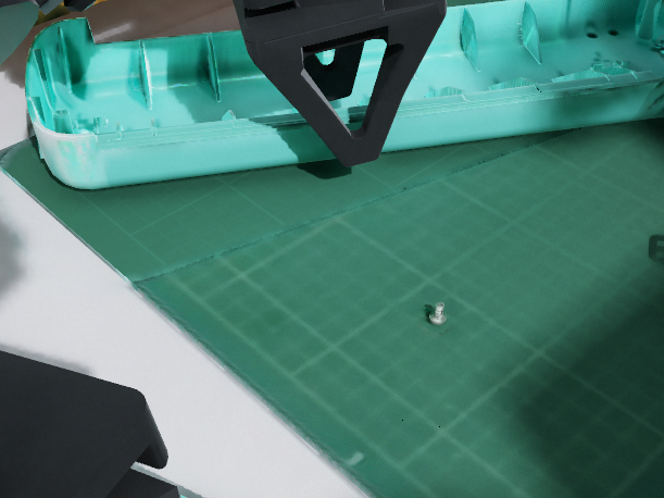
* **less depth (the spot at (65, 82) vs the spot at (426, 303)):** the spot at (426, 303)
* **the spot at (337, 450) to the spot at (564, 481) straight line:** 7.0 cm
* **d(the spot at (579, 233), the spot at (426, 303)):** 7.6 cm
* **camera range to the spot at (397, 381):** 30.8 cm
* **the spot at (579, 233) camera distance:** 36.9 cm
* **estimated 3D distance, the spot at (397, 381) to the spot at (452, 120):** 13.2 cm
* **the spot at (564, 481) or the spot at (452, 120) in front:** the spot at (564, 481)
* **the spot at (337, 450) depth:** 28.6 cm
